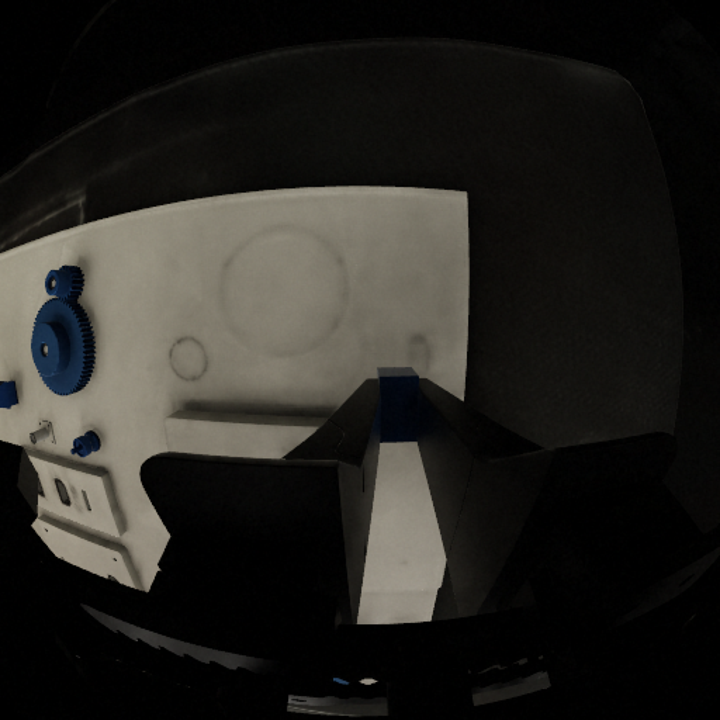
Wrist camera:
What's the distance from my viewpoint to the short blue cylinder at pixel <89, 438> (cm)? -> About 16 cm.
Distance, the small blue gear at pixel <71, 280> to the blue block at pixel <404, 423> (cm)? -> The distance is about 20 cm.
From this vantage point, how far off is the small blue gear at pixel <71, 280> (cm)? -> Estimated at 15 cm.
